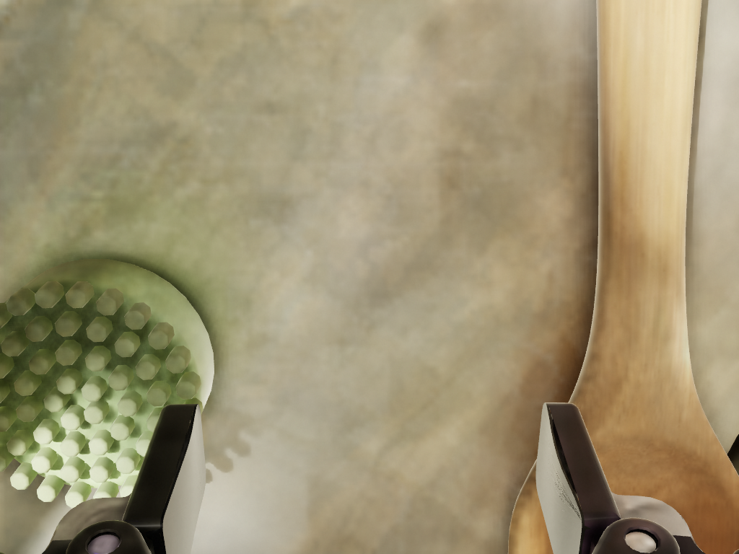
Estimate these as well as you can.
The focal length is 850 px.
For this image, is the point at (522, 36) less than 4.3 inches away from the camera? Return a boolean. False
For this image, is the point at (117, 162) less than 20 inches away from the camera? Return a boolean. True
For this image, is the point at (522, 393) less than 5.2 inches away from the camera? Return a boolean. False
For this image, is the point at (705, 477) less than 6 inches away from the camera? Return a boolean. False
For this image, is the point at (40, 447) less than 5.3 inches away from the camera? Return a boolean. False
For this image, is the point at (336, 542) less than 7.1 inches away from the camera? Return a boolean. False
